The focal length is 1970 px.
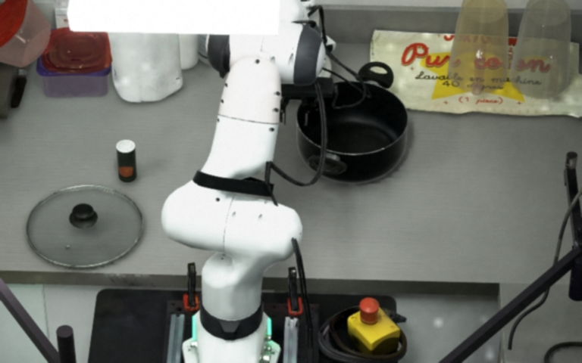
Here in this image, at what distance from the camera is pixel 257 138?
11.402ft

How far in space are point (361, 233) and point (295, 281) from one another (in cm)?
26.2

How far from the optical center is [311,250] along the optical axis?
407.3cm

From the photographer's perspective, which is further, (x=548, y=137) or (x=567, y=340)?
(x=548, y=137)

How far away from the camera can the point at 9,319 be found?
416.0 cm

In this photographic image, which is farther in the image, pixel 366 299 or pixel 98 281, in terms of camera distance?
pixel 98 281

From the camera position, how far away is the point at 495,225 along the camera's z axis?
413.0 centimetres

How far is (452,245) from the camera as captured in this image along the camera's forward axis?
4.087 metres

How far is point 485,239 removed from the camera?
13.452 feet

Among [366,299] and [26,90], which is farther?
[26,90]

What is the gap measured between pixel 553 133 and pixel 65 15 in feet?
3.712

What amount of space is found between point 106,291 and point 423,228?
0.683 m

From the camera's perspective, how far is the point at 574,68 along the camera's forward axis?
4.498 metres

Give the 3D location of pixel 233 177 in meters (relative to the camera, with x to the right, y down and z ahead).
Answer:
(-0.103, -0.007, 3.490)

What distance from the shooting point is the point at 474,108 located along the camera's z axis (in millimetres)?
4391

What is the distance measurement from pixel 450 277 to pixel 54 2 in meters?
1.167

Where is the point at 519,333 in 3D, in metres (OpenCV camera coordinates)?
(0.453, 0.301, 3.908)
